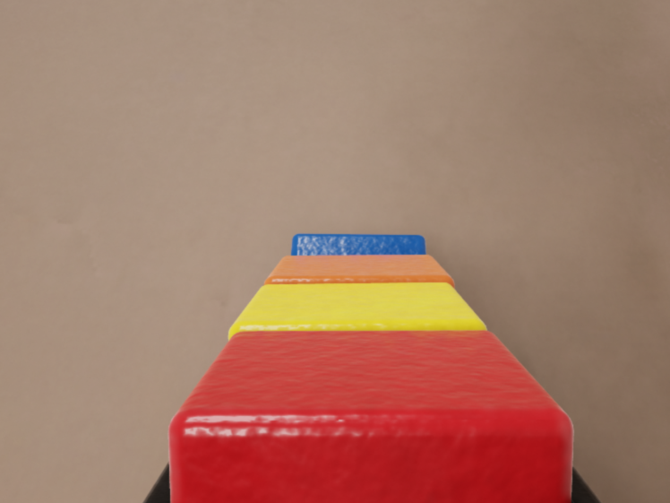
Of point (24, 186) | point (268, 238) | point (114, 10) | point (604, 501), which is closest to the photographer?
point (604, 501)

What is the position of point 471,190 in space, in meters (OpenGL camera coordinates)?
(0.065, 0.029, -0.344)

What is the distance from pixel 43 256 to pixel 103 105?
0.10 meters

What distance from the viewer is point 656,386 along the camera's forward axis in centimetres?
27.7

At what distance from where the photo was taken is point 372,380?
9.9 centimetres

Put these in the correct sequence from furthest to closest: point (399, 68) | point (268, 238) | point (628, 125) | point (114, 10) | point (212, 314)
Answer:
point (114, 10) → point (399, 68) → point (628, 125) → point (268, 238) → point (212, 314)

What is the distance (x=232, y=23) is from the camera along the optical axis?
43.0cm

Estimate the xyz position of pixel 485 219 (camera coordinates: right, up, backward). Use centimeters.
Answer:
(6.9, 1.5, -33.2)

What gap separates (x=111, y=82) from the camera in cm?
39.7

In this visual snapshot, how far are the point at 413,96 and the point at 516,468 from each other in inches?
12.70

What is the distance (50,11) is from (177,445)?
420mm

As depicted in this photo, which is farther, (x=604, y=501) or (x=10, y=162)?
(x=10, y=162)

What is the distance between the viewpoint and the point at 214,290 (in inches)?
12.15

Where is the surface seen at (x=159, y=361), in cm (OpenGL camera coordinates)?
(-6.9, -4.4, -28.7)

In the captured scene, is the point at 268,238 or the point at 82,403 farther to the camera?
the point at 268,238

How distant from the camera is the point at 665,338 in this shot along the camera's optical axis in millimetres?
291

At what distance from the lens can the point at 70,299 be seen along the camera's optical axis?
0.31 meters

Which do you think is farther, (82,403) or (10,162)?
(10,162)

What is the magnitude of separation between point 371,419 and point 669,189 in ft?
1.00

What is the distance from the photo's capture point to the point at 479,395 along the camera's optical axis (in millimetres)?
91

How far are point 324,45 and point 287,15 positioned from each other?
0.121 ft

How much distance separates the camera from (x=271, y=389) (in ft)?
0.31

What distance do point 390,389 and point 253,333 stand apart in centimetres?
4.1
